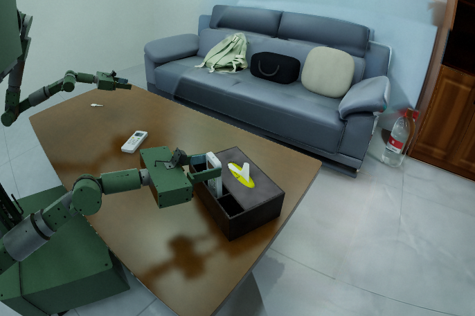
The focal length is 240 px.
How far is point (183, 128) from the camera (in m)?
0.991
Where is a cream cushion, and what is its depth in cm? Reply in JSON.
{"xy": [325, 67], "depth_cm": 155.6}
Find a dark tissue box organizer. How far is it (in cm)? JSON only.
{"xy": [257, 202], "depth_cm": 55.0}
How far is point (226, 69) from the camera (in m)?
1.837
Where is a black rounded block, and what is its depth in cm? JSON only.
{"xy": [291, 67], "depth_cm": 163.8}
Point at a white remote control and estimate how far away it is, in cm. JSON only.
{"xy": [134, 138], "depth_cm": 87.3}
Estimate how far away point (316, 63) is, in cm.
158.7
